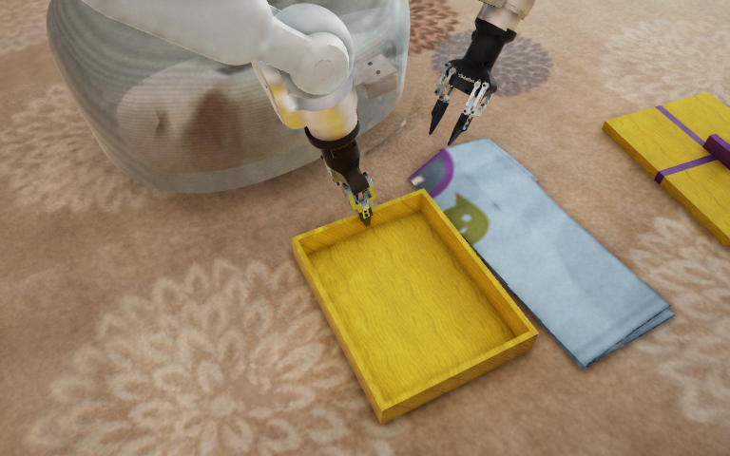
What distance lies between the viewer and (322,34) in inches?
20.96

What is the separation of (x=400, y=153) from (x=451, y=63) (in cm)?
17.8

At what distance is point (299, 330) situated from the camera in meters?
0.734

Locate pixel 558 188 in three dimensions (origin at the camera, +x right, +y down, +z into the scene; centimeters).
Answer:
(32.4, -6.6, 90.0)

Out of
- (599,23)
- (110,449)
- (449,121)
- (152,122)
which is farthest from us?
(599,23)

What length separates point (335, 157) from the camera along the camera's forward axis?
0.669 m

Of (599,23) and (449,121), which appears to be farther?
(599,23)

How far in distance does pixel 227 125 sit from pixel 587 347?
57.4 centimetres

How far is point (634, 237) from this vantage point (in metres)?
0.831

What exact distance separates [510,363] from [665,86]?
72.8 centimetres

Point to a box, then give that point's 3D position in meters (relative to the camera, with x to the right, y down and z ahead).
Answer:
[373, 296], at (0.011, 0.098, 0.761)

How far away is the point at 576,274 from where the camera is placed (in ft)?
2.547

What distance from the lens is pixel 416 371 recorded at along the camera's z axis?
0.687 m

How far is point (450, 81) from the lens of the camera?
879 millimetres

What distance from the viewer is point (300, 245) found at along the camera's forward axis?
2.537ft

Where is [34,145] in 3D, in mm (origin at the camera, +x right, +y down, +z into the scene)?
(-608, -151, 987)

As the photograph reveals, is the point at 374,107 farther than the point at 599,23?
No

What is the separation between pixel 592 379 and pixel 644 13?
98.2 centimetres
